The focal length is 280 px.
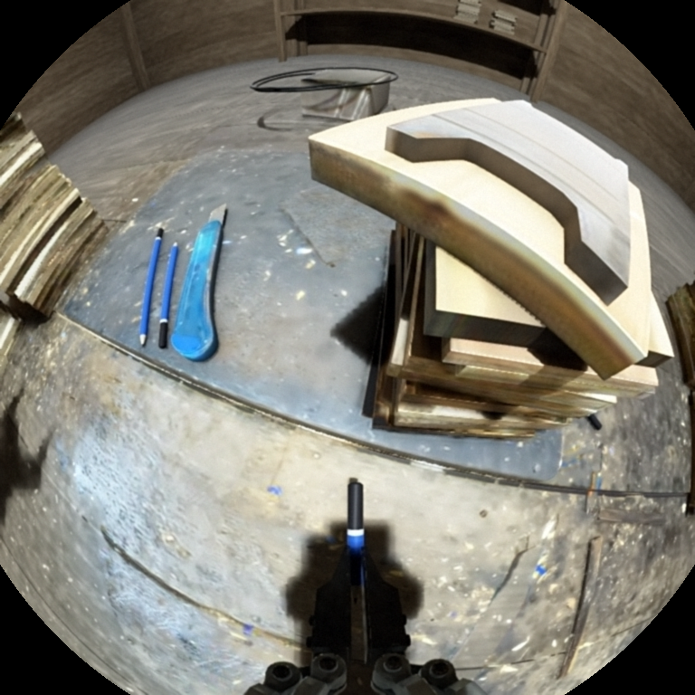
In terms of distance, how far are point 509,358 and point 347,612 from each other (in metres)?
0.097

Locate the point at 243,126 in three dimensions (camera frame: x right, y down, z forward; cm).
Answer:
(-23.1, -49.3, 46.3)

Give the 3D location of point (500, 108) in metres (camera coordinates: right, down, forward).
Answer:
(0.073, -0.114, 0.085)

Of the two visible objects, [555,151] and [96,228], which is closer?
[555,151]

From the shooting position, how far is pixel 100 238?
0.997ft

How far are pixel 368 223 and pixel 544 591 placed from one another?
15.42 inches

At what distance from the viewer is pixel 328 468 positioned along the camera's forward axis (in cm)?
19.3

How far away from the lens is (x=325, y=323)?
0.703 feet

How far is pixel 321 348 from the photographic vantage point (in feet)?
0.673

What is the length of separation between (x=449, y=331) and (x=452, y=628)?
0.239 m

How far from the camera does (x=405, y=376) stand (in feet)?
0.381

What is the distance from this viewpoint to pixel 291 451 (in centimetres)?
19.8

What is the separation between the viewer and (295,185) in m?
0.300

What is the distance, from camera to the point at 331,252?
0.812 feet

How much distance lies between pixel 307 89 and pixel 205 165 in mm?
212

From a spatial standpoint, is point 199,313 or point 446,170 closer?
point 446,170

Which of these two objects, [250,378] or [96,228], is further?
[96,228]
